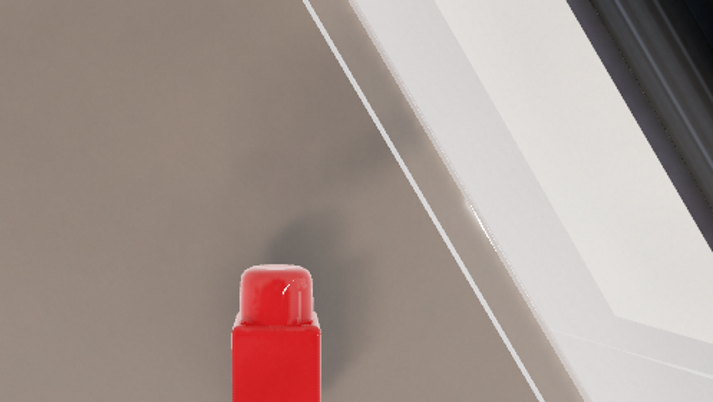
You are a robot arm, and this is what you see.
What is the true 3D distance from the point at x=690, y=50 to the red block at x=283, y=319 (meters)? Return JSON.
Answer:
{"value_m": 0.166}
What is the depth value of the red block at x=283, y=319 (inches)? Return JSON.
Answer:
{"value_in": 9.9}
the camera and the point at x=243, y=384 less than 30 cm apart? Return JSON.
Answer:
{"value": true}
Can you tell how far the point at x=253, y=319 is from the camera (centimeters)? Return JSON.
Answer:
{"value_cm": 25.4}
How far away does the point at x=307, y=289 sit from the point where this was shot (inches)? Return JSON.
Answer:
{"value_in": 10.2}
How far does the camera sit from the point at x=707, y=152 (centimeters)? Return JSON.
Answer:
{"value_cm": 12.5}
